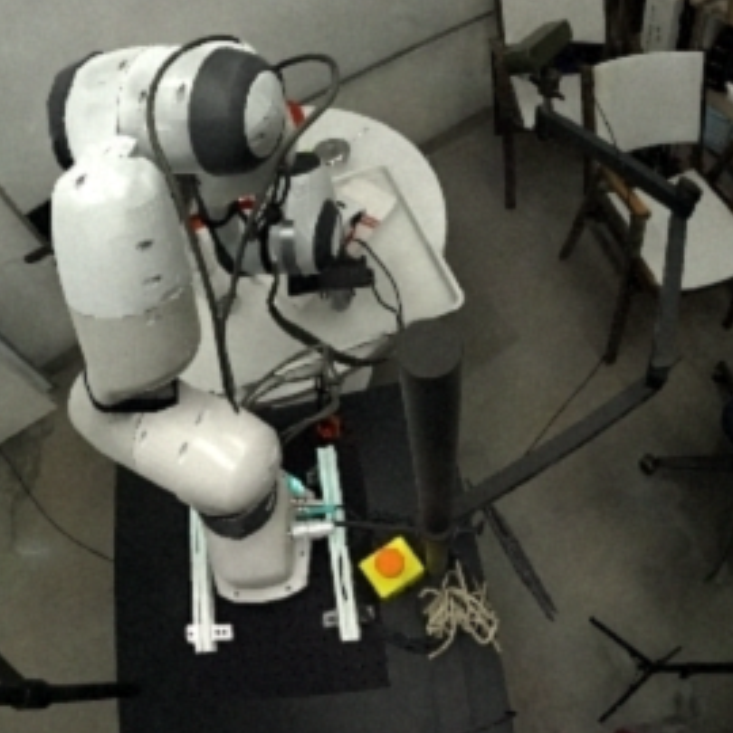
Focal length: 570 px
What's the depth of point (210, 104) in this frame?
35.5 cm

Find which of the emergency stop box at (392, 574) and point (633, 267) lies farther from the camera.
point (633, 267)

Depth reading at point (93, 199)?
35.0 cm

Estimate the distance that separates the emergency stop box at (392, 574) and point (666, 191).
58.5 cm

